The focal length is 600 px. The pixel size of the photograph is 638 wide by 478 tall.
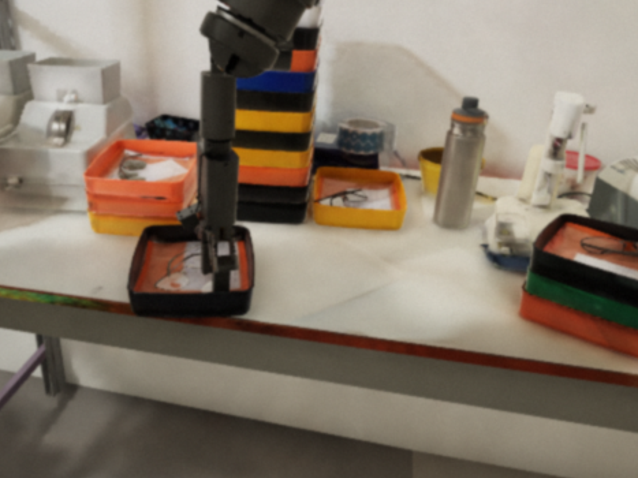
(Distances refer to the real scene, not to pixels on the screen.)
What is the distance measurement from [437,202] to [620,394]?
46.9 centimetres

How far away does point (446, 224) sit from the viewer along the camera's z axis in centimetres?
117.9

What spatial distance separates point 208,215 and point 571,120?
2.028 feet

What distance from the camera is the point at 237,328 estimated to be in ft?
2.807

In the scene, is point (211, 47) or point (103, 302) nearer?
point (211, 47)

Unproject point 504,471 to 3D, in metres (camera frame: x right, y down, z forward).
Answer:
(0.545, 0.687, 1.835)

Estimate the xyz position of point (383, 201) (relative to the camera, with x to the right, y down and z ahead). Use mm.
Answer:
(131, -77, 1252)

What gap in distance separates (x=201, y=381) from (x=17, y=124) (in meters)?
1.002

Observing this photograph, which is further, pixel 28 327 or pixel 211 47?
pixel 28 327

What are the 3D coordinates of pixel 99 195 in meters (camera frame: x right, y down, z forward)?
(-0.384, -0.075, 1.024)

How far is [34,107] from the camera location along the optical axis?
1191 millimetres

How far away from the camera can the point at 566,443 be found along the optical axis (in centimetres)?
178.3

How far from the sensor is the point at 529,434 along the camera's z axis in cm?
179.0

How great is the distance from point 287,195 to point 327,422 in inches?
39.45

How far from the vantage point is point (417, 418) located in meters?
1.825

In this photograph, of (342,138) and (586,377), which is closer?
(586,377)

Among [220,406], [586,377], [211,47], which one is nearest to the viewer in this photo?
[211,47]

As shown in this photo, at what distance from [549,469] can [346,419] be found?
0.604 meters

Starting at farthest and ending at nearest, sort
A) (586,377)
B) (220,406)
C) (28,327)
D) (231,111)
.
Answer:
(220,406) → (28,327) → (586,377) → (231,111)

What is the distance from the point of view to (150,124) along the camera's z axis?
1.447m

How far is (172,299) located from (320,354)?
23.3 centimetres

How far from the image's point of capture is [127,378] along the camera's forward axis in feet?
6.344

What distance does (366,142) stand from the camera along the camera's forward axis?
1.307m
